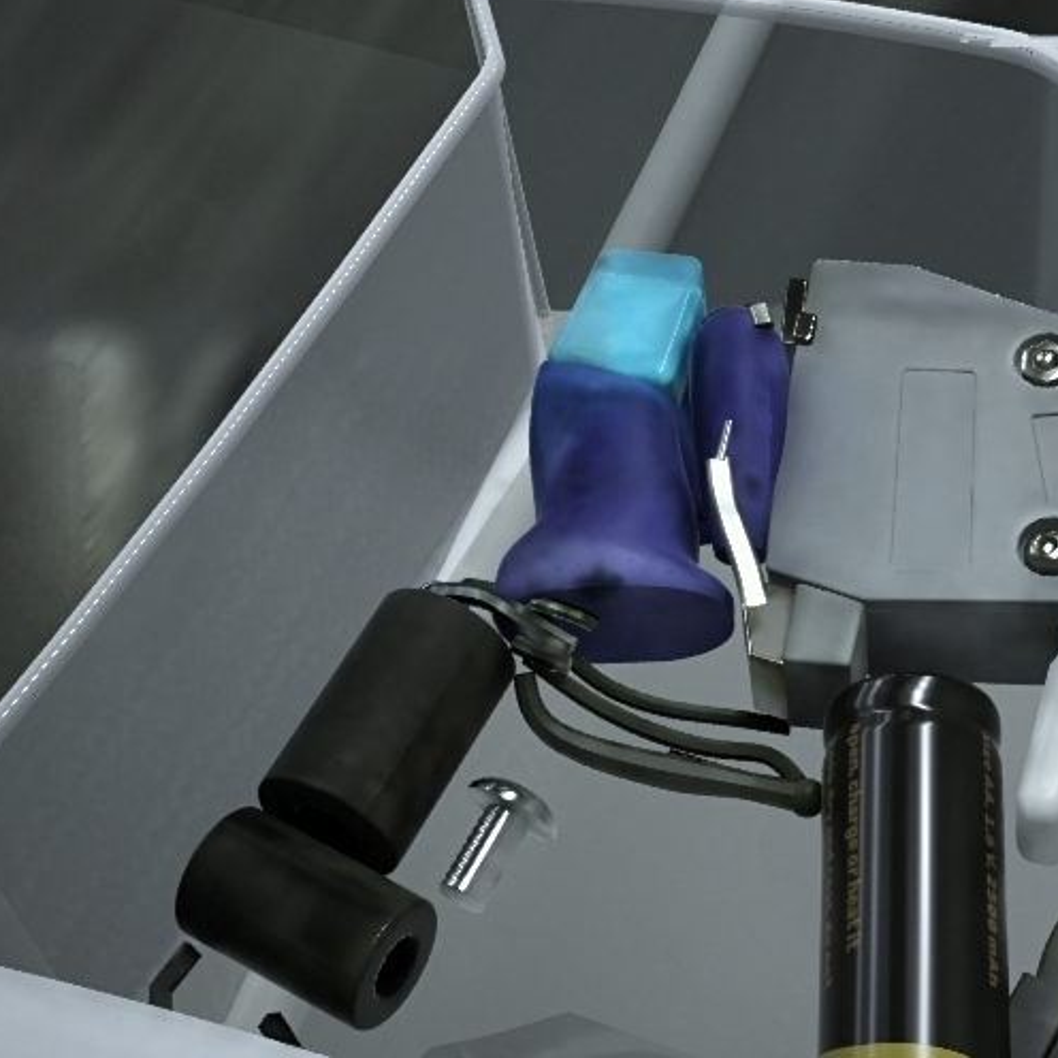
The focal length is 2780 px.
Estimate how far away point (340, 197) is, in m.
1.571
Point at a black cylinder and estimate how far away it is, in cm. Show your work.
Location: (376, 741)
Edges: (326, 684), (458, 766)
Size in pixels = sqrt((458 - 326)^2 + (766 - 684)^2) = 155 px
Actual size ≈ 1.2 cm
Depth = focal length * actual size / size in pixels = 2780 * 1.2 / 155 = 21.5 cm
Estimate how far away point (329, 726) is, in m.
0.217
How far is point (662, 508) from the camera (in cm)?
23.0
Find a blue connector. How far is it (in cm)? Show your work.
Location: (602, 453)
Edges: (616, 663), (696, 258)
Size in pixels = sqrt((696 - 616)^2 + (663 - 258)^2) = 413 px
Actual size ≈ 3.7 cm
Depth = focal length * actual size / size in pixels = 2780 * 3.7 / 413 = 24.9 cm
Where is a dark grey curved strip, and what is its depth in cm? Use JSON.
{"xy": [1039, 995], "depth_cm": 20.5}
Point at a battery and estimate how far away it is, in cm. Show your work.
Location: (943, 984)
Edges: (821, 863), (1004, 863)
Size in pixels = 1004 - 821 = 183 px
Actual size ≈ 1.4 cm
Depth = focal length * actual size / size in pixels = 2780 * 1.4 / 183 = 21.3 cm
